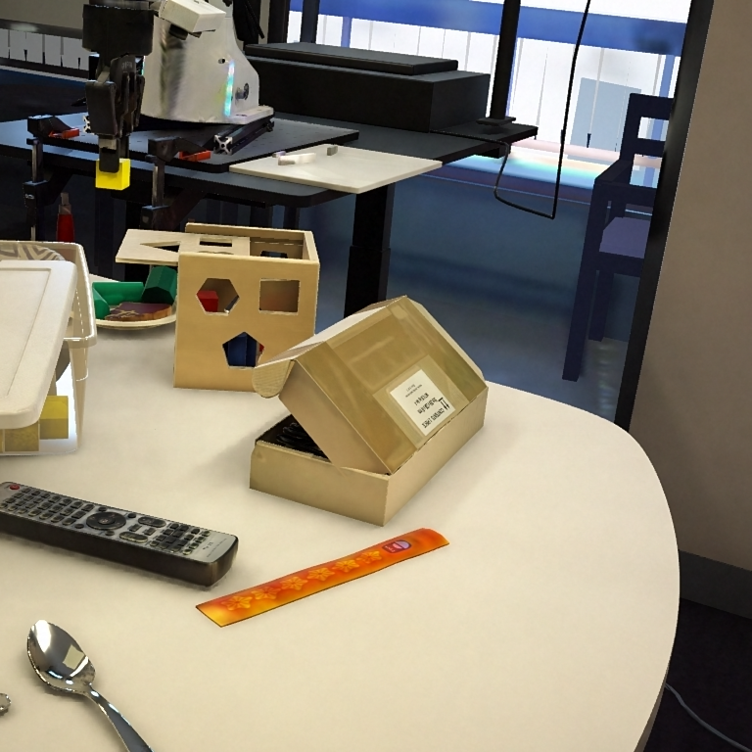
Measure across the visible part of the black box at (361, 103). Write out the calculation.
Physical span ≈ 9.4 cm
Edges: (360, 124), (365, 70)
Span in pixels = √((365 - 360)² + (124 - 70)²) = 54 px
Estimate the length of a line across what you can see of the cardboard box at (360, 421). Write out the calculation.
Physical span ≈ 16.8 cm
Edges: (289, 349), (424, 485)
Span in pixels = √((424 - 289)² + (485 - 349)²) = 192 px
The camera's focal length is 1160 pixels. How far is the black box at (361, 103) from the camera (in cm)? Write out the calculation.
Depth = focal length · physical span / span in pixels = 1160 · 9.4 / 54 = 201.9 cm
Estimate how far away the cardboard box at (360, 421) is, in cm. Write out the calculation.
Depth = focal length · physical span / span in pixels = 1160 · 16.8 / 192 = 101.5 cm
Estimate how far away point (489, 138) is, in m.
2.055
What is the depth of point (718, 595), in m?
2.347
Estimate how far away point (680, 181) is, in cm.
216.8
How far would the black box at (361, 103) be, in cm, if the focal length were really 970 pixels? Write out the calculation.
Depth = focal length · physical span / span in pixels = 970 · 9.4 / 54 = 168.9 cm
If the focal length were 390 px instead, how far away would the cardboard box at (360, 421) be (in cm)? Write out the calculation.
Depth = focal length · physical span / span in pixels = 390 · 16.8 / 192 = 34.1 cm
